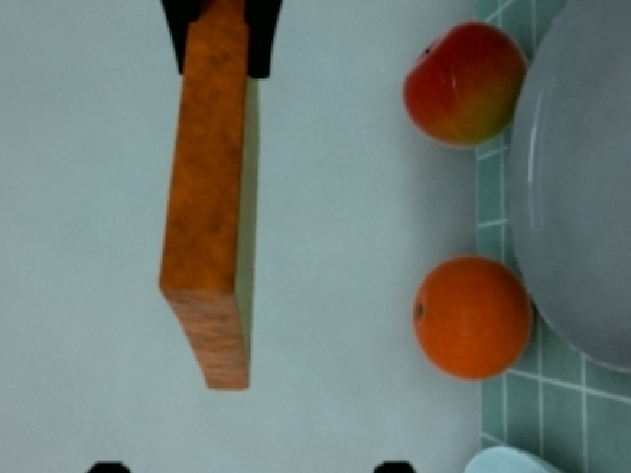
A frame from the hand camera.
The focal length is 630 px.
Length of the straight line joining the orange fruit at (462, 300) and the red fruit at (467, 58)?
=> 13.4 cm.
What is the distance between the camera and the red fruit at (467, 58)?
=> 34.7 cm.
Estimate how far from the lens the orange fruit at (462, 300) is.
=> 34.5 cm.
Quick one: depth of the surface at (201, 149)?
=> 13.5 cm.
Check whether the distance from the camera to the surface at (42, 237) exceeds 30 cm. Return a boolean.
=> True
does the bread slice at (218, 214) sit closer to the lens than the surface at (243, 388) does
Return a boolean.
=> True
Please report the distance between the lens and the surface at (33, 342).
=> 37.6 cm.
Figure out whether the surface at (306, 379) or the surface at (569, 313) is nearer the camera.
=> The surface at (569, 313).
